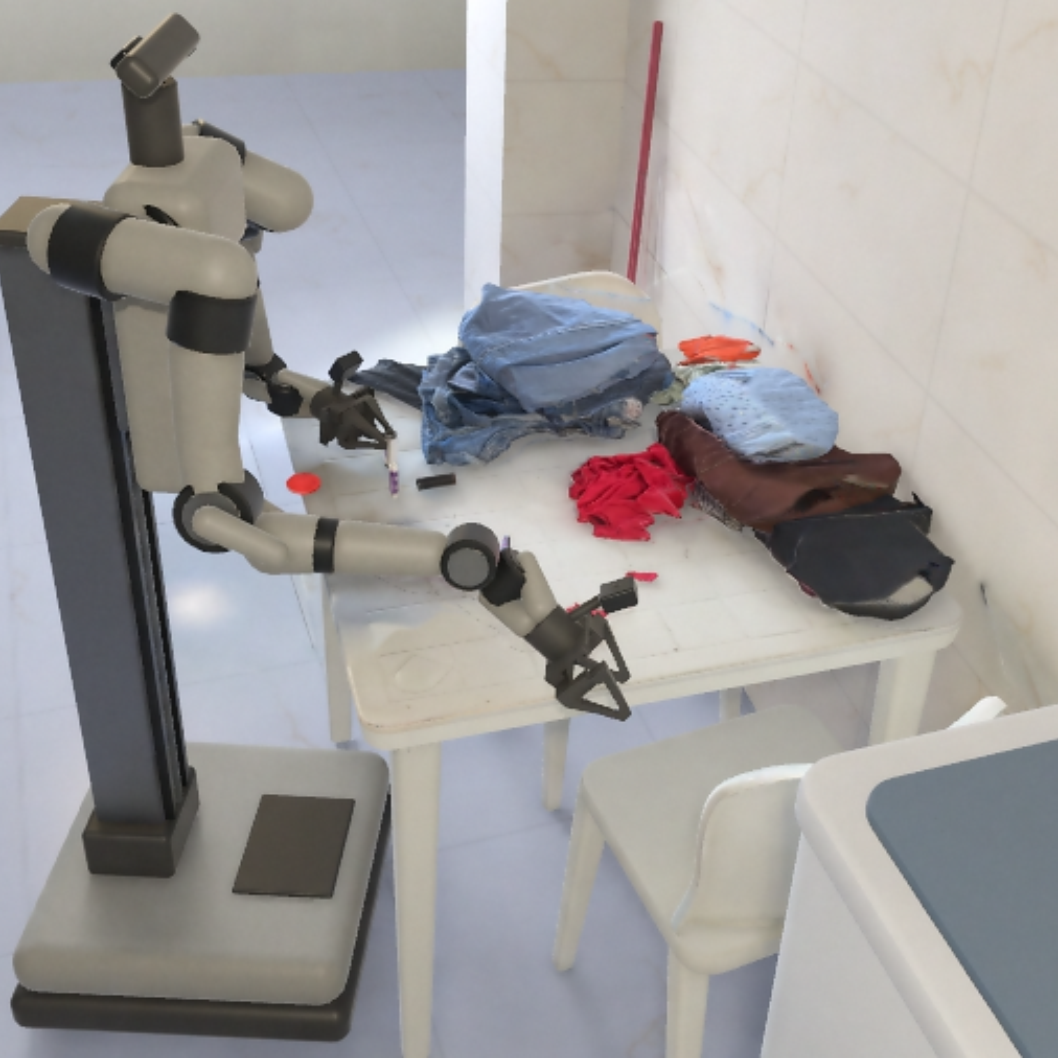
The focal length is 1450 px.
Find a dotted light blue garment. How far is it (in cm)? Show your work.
Pixel: (778, 402)
Edge pixels: (681, 414), (838, 414)
Span in pixels = 838 − 681 = 157 px
Real span ≈ 23.8 cm
Depth = focal length × real span ÷ span in pixels = 1450 × 23.8 ÷ 157 = 219.8 cm
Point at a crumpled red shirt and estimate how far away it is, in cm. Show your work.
Pixel: (640, 486)
Edge pixels: (577, 507), (687, 484)
Span in pixels = √((687 − 577)² + (507 − 484)²) = 112 px
Real span ≈ 17.5 cm
Depth = focal length × real span ÷ span in pixels = 1450 × 17.5 ÷ 112 = 226.6 cm
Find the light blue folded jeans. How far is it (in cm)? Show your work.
Pixel: (530, 343)
Edge pixels: (458, 338), (641, 370)
Span in pixels = √((641 − 458)² + (370 − 338)²) = 186 px
Real span ≈ 30.1 cm
Depth = focal length × real span ÷ span in pixels = 1450 × 30.1 ÷ 186 = 234.7 cm
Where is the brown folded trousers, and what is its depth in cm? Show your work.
Pixel: (852, 486)
Edge pixels: (667, 459), (868, 501)
Span in pixels = √((868 − 667)² + (501 − 459)²) = 205 px
Real span ≈ 31.4 cm
Depth = focal length × real span ÷ span in pixels = 1450 × 31.4 ÷ 205 = 222.1 cm
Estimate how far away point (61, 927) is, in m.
2.085
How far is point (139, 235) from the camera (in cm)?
151.2
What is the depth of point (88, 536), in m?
1.872
